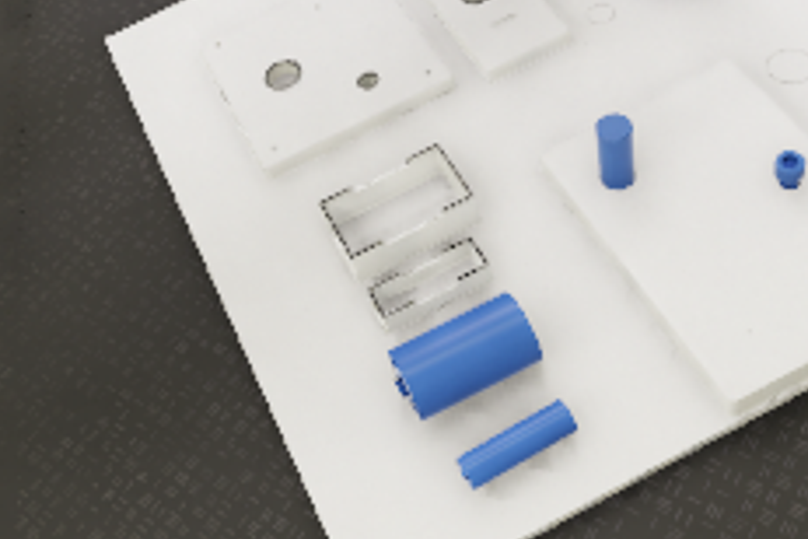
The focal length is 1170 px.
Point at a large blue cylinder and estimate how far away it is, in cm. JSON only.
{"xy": [494, 323], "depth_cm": 48.6}
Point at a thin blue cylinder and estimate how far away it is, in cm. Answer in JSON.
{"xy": [480, 470], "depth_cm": 46.9}
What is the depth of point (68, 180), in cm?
64.9
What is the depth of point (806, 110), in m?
0.555
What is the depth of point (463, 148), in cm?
59.0
